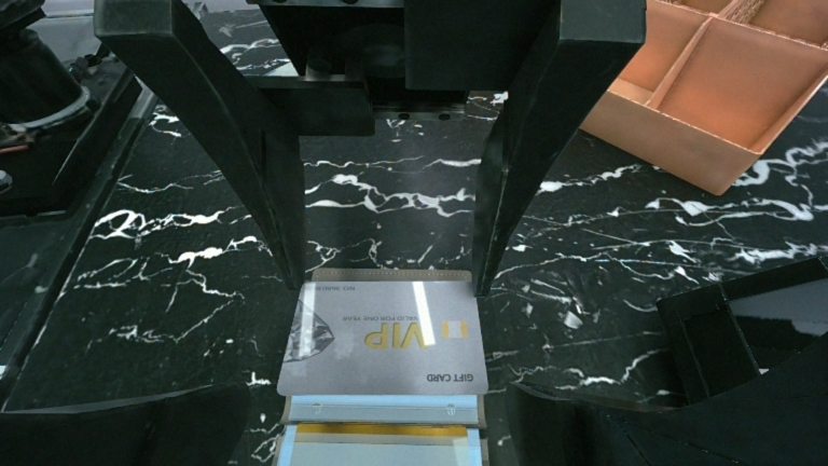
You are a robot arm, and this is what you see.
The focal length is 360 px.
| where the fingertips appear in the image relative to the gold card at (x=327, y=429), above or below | above |
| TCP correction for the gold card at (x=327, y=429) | 1 inch to the left, 3 inches down |
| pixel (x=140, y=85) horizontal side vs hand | left |
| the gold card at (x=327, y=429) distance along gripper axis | 1 inch |
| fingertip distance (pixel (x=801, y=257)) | 12 inches |
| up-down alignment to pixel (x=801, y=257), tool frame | 1 inch down |
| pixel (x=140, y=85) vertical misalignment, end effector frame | 3 inches up |
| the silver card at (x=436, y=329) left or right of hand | right |
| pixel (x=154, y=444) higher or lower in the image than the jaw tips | lower |
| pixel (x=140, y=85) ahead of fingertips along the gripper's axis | 13 inches |
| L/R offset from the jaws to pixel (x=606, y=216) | 6 inches to the right |
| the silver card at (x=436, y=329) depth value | 6 inches |
